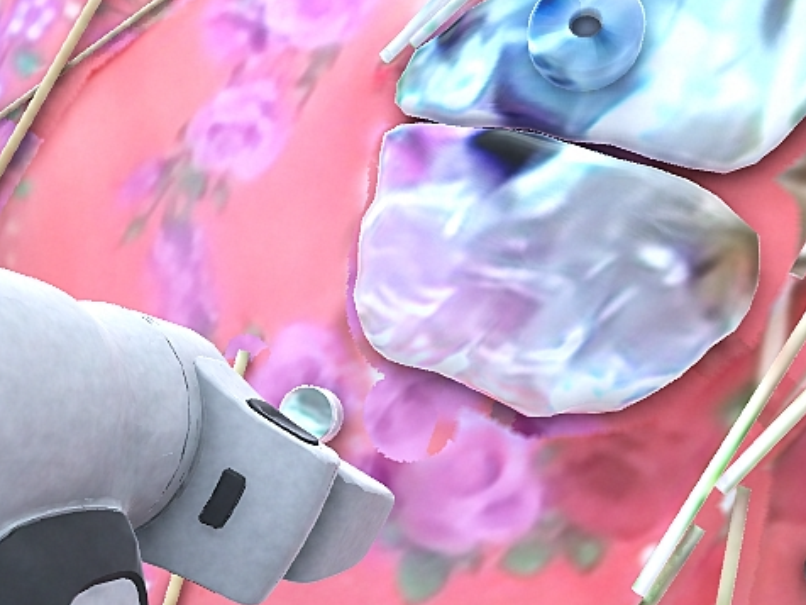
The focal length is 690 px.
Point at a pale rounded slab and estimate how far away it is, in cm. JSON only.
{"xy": [546, 265], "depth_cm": 45.1}
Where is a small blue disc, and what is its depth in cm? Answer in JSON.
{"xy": [574, 36], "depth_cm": 47.4}
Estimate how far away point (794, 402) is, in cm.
43.2
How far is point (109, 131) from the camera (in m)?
0.59
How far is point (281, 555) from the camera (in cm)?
25.5
